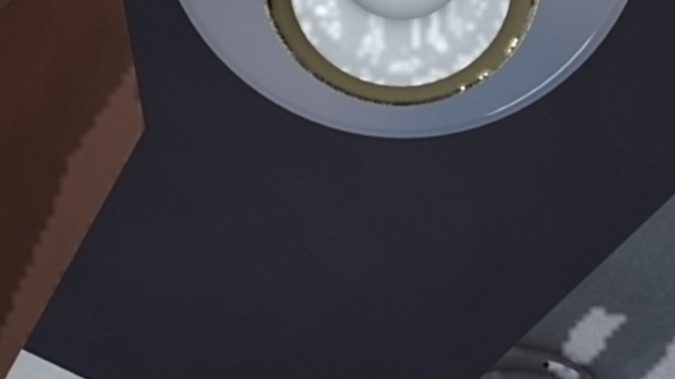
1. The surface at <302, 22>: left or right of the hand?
Left for the surface at <302, 22>.
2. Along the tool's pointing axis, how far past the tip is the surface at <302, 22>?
Still 0.006 meters.
